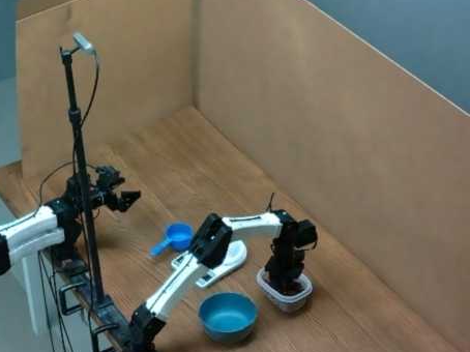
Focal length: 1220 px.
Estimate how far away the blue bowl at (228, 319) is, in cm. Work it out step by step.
Real span: about 16.1 cm
Edges: (200, 317), (255, 317)
Apparent span = 255 - 200 = 55 px
Distance from the camera = focal length * real span / apparent span = 1220 * 16.1 / 55 = 357.1 cm
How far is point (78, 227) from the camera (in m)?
3.733
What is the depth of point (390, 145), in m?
3.388
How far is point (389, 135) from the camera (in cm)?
337.5
